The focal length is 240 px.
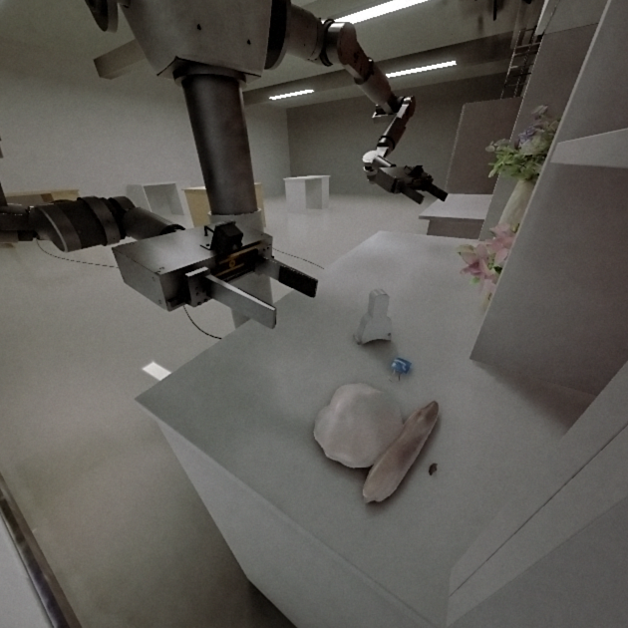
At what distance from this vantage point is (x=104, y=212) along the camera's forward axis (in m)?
0.33

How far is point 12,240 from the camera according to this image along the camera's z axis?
1.530ft

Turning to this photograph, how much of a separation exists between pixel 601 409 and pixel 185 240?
34.6 centimetres

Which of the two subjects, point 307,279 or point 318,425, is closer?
point 318,425

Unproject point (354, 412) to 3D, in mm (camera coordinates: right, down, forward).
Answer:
(44, 109, 270)

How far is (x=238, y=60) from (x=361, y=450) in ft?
2.56

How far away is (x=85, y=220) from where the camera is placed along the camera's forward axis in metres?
0.32

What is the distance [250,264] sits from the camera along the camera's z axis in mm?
329

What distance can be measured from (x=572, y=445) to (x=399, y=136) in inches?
45.08

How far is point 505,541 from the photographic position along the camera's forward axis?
4.38 inches

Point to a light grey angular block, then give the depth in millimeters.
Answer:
(372,325), 379 millimeters

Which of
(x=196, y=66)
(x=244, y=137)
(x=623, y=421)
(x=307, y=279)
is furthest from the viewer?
(x=244, y=137)

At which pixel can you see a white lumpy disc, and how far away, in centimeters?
[354, 440], 24.3 centimeters

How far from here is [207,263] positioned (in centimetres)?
27.0

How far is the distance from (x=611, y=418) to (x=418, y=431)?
0.20 m

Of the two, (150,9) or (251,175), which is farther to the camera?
(251,175)

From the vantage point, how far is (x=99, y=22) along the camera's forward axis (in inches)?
18.60

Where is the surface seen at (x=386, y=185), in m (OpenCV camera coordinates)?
(0.228, -0.405, 0.778)

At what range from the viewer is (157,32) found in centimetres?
46.6
